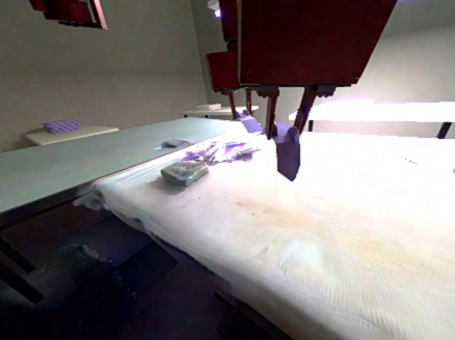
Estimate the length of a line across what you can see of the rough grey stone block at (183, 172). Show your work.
True span ≈ 11.0 cm
Edge pixels: (169, 181), (203, 162)
Span in pixels = √((203 − 169)² + (181 − 162)²) = 39 px
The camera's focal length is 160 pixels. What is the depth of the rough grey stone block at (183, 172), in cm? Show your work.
Distance from the camera = focal length × true span ÷ span in pixels = 160 × 11.0 ÷ 39 = 45.1 cm
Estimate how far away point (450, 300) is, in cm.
16.9
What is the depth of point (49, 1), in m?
0.252
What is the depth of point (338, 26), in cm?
15.7
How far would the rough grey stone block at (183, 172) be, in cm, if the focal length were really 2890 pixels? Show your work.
Distance from the camera = focal length × true span ÷ span in pixels = 2890 × 11.0 ÷ 39 = 815.1 cm
